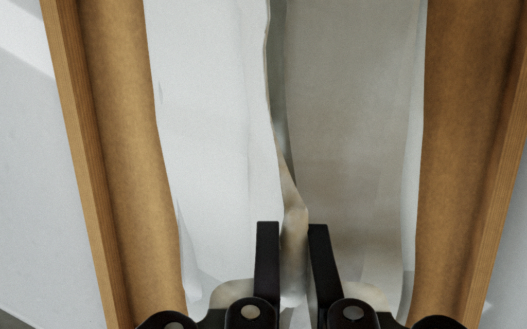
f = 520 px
Q1. Can you tell me the distance from the gripper's fingers to the wooden tray wall located at (510, 129), in m?
A1. 0.109

